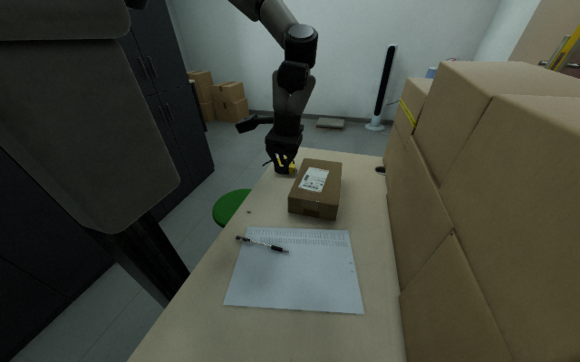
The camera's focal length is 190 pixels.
### Estimate the real-world distance between the brown shipping box at (303, 200) and the pen at (263, 244).
About 0.169 m apart.

### What is the distance between the camera and the pen at (263, 244)?
About 0.520 m from the camera.

### Which is at a greater distance from the camera, the brown shipping box at (303, 200) or the spot at pixel (450, 189)?
The brown shipping box at (303, 200), it's more distant.

